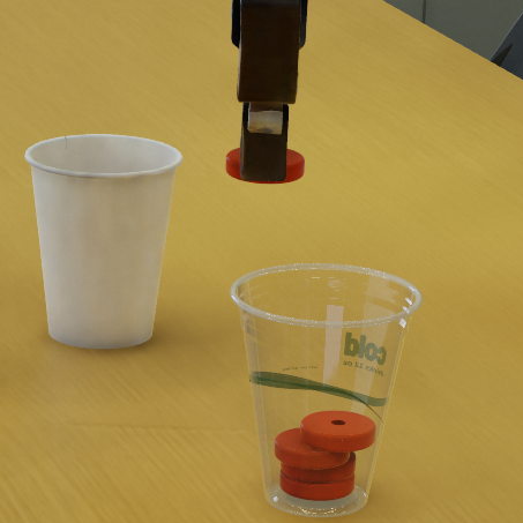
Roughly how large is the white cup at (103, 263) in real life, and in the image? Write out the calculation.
Actual span ≈ 13.1 cm
Edges: (103, 133), (103, 348)
Span in pixels = 348 − 133 = 215 px
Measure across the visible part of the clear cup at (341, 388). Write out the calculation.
Actual span ≈ 12.7 cm
Edges: (320, 263), (362, 507)
Span in pixels = √((362 − 320)² + (507 − 263)²) = 248 px
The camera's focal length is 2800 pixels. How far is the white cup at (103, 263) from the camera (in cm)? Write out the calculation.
Distance from the camera = focal length × actual span ÷ span in pixels = 2800 × 13.1 ÷ 215 = 170.6 cm
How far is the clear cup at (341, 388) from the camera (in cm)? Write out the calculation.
Distance from the camera = focal length × actual span ÷ span in pixels = 2800 × 12.7 ÷ 248 = 143.4 cm
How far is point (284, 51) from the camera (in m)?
1.269
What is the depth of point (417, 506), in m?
1.410
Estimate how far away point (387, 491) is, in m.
1.427
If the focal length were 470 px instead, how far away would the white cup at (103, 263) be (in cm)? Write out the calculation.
Distance from the camera = focal length × actual span ÷ span in pixels = 470 × 13.1 ÷ 215 = 28.6 cm
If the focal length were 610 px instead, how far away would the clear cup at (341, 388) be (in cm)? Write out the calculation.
Distance from the camera = focal length × actual span ÷ span in pixels = 610 × 12.7 ÷ 248 = 31.2 cm
